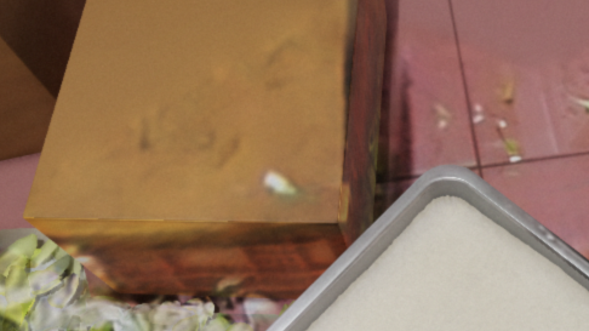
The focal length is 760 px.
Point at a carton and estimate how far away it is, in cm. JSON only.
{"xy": [192, 149], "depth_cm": 80.0}
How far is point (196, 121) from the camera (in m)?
0.815
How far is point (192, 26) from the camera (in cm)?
87.7
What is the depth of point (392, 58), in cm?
112.5
